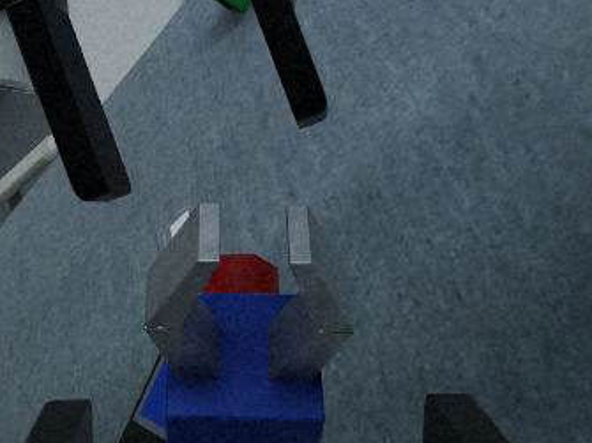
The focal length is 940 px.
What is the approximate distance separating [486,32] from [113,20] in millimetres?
1006

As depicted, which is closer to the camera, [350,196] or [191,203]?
[350,196]

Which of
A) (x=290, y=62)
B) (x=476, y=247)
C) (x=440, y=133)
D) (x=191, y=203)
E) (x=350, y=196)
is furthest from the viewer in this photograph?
(x=191, y=203)

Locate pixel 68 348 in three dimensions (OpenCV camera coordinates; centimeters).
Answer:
(-14.7, 8.2, 59.4)

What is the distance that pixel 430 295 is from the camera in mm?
370

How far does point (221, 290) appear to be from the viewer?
0.17 metres

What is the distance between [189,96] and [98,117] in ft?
1.51

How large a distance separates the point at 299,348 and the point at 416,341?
242 millimetres

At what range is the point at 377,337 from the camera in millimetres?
381

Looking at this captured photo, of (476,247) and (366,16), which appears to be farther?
(366,16)

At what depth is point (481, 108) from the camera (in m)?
0.40

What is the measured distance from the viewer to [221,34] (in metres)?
0.64

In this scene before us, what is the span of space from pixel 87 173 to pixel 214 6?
0.53 meters

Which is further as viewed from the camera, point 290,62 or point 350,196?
point 350,196

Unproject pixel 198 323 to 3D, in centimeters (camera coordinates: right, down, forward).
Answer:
(-1.4, 1.4, 13.0)

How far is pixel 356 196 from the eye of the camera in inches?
17.15

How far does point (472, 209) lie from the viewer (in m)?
0.37

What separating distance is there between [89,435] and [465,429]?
0.05 m

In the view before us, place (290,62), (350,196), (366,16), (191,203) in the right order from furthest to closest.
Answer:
(191,203) → (366,16) → (350,196) → (290,62)

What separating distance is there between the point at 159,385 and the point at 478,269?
16.4 cm

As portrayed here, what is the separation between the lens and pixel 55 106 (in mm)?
162

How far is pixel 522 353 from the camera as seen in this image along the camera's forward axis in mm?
324

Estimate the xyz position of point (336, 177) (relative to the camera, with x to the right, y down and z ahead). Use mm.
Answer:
(19, -21, 455)
